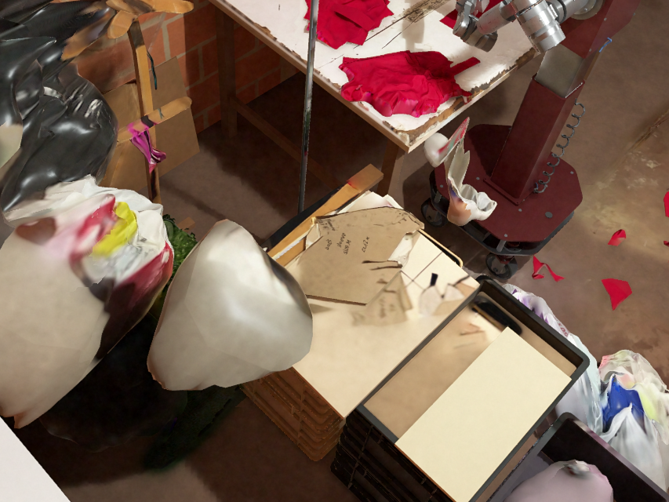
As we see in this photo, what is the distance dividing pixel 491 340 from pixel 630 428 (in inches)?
25.37

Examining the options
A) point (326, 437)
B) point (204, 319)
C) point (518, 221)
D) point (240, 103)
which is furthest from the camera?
point (240, 103)

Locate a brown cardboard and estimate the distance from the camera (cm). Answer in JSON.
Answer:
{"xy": [375, 234], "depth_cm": 221.2}

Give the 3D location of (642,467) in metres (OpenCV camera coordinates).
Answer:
(0.993, 0.696, 2.327)

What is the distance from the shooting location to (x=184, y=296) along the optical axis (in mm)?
1917

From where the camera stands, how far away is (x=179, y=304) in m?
1.91

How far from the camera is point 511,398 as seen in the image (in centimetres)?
198.7

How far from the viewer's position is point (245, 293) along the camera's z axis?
195.8 cm

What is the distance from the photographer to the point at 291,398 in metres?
2.25

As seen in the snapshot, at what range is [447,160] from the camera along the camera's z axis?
248.4cm

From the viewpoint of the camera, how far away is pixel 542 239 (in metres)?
2.70

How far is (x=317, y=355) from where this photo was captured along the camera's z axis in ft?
6.55

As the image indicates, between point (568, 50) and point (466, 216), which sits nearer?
point (568, 50)

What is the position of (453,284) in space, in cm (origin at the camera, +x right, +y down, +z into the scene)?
(35.4, 9.9, 216.1)

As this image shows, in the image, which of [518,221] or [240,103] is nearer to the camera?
[518,221]

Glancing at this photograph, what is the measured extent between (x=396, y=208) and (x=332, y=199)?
20.1 cm

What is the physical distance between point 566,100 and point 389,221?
0.72 m

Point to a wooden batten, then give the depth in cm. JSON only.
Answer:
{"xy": [285, 234], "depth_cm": 219.7}

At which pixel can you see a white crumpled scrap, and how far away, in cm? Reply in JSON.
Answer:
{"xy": [482, 207], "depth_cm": 253.8}

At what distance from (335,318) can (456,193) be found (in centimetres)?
70.1
